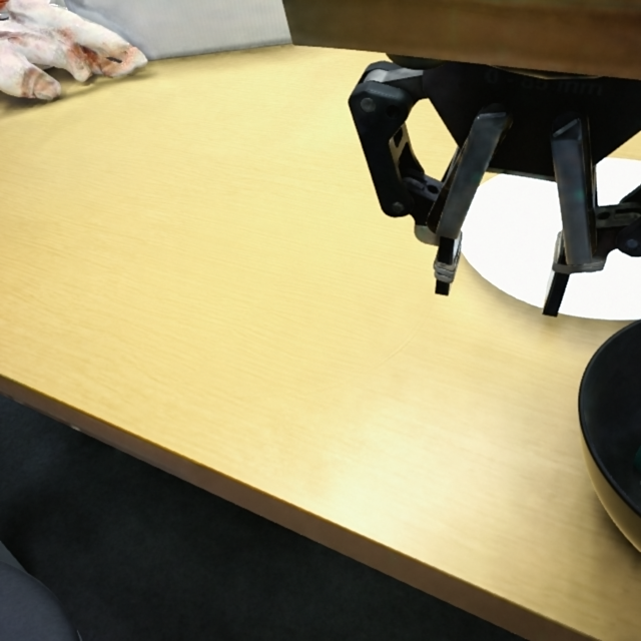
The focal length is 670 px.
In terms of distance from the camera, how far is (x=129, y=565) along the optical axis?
148.9 cm

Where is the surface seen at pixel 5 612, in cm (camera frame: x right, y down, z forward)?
(-26.5, 24.6, 56.2)

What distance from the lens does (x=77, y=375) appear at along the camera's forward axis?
495 mm

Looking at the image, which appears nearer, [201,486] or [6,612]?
[201,486]

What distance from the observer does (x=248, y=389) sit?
463 mm

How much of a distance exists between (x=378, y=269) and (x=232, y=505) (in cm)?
116.2

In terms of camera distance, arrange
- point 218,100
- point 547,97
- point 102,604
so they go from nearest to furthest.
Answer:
1. point 547,97
2. point 218,100
3. point 102,604

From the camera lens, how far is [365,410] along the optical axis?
1.432 ft

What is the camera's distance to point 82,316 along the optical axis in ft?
1.790

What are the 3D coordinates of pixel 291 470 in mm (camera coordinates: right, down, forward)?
(-17, 92, 408)

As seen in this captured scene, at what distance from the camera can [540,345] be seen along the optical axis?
1.510 ft

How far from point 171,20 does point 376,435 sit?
739mm

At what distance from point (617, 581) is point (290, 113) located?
0.610 meters

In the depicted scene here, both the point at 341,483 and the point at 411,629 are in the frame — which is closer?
the point at 341,483

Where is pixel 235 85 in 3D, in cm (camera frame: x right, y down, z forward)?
(-10.9, -30.4, 86.3)

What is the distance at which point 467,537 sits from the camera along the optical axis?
36.2cm

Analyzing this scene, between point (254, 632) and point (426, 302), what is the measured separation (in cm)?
107.8

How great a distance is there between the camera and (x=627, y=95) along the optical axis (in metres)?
0.225

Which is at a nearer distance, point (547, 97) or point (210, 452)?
point (547, 97)

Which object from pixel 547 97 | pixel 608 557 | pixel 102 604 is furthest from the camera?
pixel 102 604

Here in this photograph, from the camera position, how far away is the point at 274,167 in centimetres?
69.0

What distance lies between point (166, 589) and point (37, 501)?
0.444 meters

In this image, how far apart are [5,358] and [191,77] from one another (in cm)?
52.9
